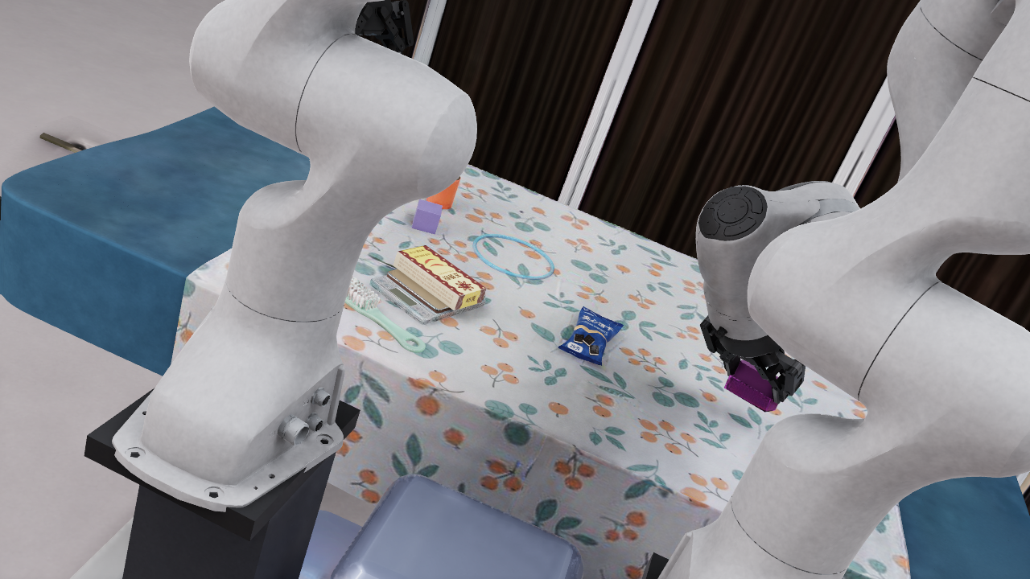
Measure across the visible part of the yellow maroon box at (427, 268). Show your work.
Real size ~ 12.6 cm
Edges: (401, 250), (476, 303)
Size in the image = sqrt((476 - 401)**2 + (303 - 250)**2) = 92 px
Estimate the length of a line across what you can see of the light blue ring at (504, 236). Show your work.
Real size ~ 13.1 cm
Edges: (473, 243), (554, 270)
Size in the image = sqrt((554 - 473)**2 + (270 - 243)**2) = 85 px
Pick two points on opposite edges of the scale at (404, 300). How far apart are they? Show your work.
Real size ~ 12.9 cm
Edges: (370, 285), (464, 312)
Size in the image = sqrt((464 - 370)**2 + (312 - 285)**2) = 98 px
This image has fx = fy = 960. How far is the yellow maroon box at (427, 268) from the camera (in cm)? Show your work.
Distance = focal length * real size / size in the image = 960 * 12.6 / 92 = 131.5 cm
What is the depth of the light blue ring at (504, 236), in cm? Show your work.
Distance = focal length * real size / size in the image = 960 * 13.1 / 85 = 148.0 cm
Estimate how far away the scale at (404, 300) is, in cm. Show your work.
Distance = focal length * real size / size in the image = 960 * 12.9 / 98 = 126.4 cm
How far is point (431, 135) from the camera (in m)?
0.75
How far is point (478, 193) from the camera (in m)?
1.66
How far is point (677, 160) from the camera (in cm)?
200.4
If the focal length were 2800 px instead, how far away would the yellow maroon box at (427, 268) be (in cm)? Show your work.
Distance = focal length * real size / size in the image = 2800 * 12.6 / 92 = 383.5 cm
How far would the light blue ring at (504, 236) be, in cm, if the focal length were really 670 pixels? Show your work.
Distance = focal length * real size / size in the image = 670 * 13.1 / 85 = 103.3 cm
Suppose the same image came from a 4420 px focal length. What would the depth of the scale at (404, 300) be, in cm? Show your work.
Distance = focal length * real size / size in the image = 4420 * 12.9 / 98 = 581.8 cm
